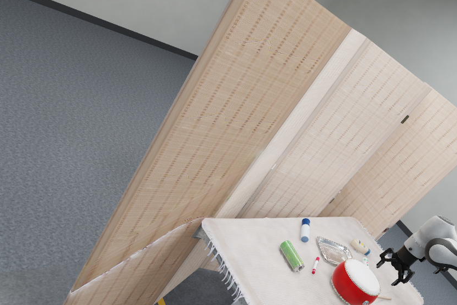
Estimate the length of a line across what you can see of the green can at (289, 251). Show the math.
Actual size ≈ 15.3 cm
Endpoints: (283, 241), (300, 269)
Size in the image = √((300 − 283)² + (269 − 241)²) = 33 px
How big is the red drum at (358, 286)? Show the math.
Actual size ≈ 23.2 cm
Endpoints: (338, 265), (372, 302)
Size in the image = √((372 − 338)² + (302 − 265)²) = 50 px
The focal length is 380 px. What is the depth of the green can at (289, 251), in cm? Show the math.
Distance = focal length × actual size / size in the image = 380 × 15.3 / 33 = 176.2 cm
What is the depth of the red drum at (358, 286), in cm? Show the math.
Distance = focal length × actual size / size in the image = 380 × 23.2 / 50 = 176.3 cm
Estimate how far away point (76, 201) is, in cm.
231.2
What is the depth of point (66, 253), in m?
2.008
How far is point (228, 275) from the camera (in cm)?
150.9
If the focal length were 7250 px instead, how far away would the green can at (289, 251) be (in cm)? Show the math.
Distance = focal length × actual size / size in the image = 7250 × 15.3 / 33 = 3361.4 cm
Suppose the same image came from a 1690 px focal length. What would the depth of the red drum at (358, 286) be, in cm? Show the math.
Distance = focal length × actual size / size in the image = 1690 × 23.2 / 50 = 784.2 cm
